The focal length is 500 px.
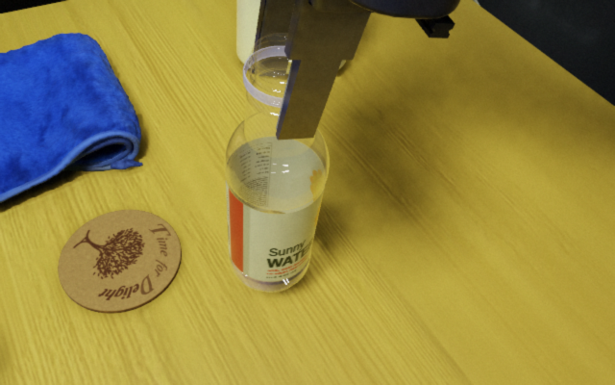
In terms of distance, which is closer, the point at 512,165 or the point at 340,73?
the point at 512,165

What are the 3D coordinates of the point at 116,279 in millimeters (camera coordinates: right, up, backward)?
(-150, -68, -389)

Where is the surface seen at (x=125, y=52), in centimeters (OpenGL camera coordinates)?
(-20.9, 16.1, -56.9)

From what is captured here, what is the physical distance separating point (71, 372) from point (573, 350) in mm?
380

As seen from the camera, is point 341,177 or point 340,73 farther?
point 340,73

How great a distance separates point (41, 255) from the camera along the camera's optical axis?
15.77 inches

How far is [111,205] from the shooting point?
437 mm

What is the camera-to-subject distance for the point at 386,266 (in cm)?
42.6

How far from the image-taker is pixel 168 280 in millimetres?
393

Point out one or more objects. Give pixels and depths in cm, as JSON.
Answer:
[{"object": "round coaster", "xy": [131, 269], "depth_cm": 39.5}, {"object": "clear water bottle", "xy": [258, 166], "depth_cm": 26.7}]

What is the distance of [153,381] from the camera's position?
34.9cm

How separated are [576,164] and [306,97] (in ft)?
1.373

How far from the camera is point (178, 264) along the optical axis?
40.3cm

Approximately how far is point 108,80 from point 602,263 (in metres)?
0.493

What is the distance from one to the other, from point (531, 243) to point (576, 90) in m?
0.259

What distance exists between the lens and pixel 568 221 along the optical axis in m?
0.477

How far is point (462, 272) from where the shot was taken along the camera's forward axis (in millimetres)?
429

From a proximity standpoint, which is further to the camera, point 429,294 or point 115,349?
point 429,294
